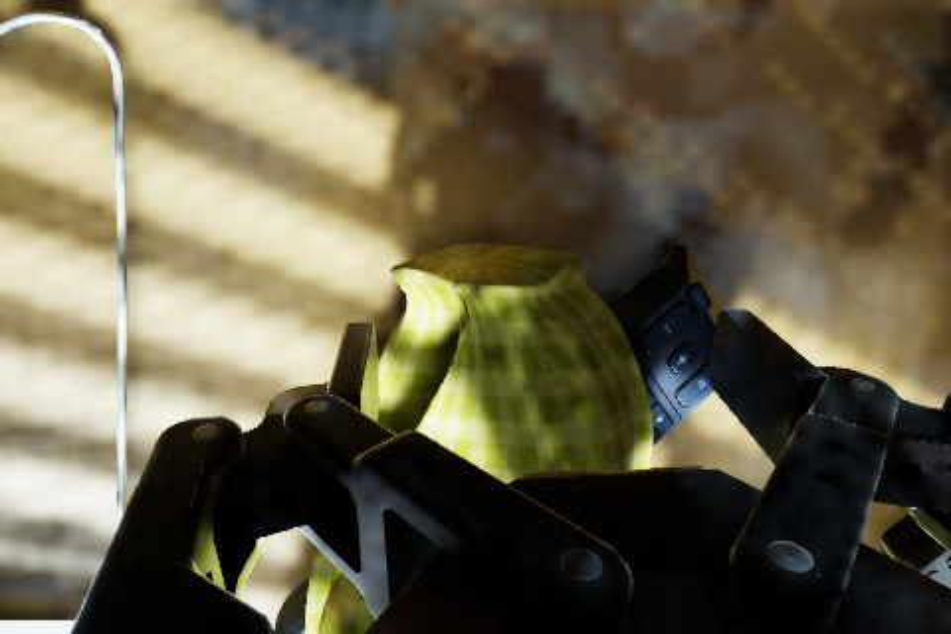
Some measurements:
How far in front of the tool tip does the surface at (195, 42) sit along the approach axis, ignoring sideways offset?
Answer: 0.2 inches
how much to move the arm left or right and up or down so it lines up with the surface at (195, 42)
Answer: 3.2 inches left / 2.8 inches up
Which way and how far, horizontally and vertically, to line the fingers up with the surface at (779, 104)?
Answer: 3.2 inches right / 2.1 inches up
The surface at (841, 10), relative to the gripper: left side or right side?
Answer: right
in my own camera frame should I move up or down so I'm pointing straight at the surface at (841, 10)
Answer: up
How far does the hand need to go straight ahead to be even with the surface at (779, 104)?
Answer: 1.9 inches
how far ahead of the gripper tips is the surface at (841, 10) along its axis
Answer: 2.1 inches
